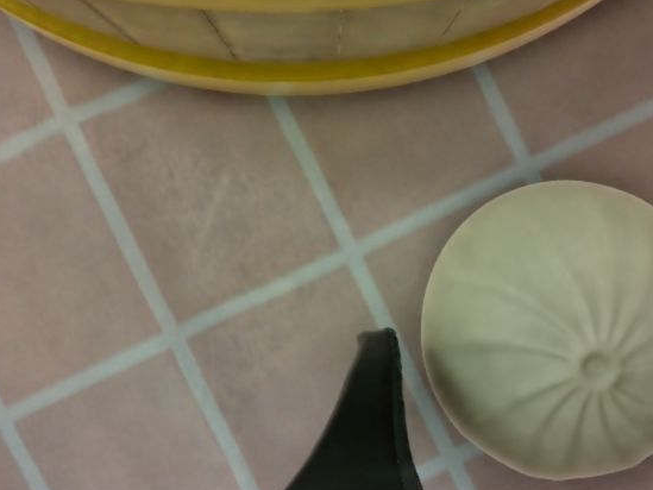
I wonder if the spot at (629, 212) is further away from the camera than the spot at (302, 379).
Options: No | Yes
Answer: No
Compare the depth of the spot at (251, 253) and the white bun at (534, 289). Which is farther?
Options: the spot at (251, 253) | the white bun at (534, 289)
Answer: the spot at (251, 253)
The spot at (557, 193) vs the spot at (597, 67), which is nearer the lens?
Options: the spot at (557, 193) | the spot at (597, 67)
Answer: the spot at (557, 193)
I'd like the distance from the camera to the spot at (478, 356).
Options: 4.1 in | 7.5 in
Answer: 4.1 in
